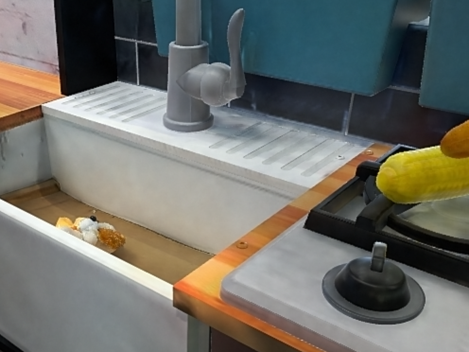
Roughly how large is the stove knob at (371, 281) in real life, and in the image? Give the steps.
Actual size ≈ 3.2 cm
Endpoints: (355, 259), (392, 311)
Size in pixels = √((392 - 355)² + (311 - 259)²) = 64 px
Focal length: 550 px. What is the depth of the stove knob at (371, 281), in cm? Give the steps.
Depth = focal length · actual size / size in pixels = 550 · 3.2 / 64 = 27.5 cm
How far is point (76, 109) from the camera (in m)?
0.58
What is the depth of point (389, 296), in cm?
26.1
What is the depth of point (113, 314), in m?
0.37
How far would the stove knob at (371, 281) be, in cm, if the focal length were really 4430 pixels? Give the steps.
Depth = focal length · actual size / size in pixels = 4430 · 3.2 / 64 = 221.5 cm
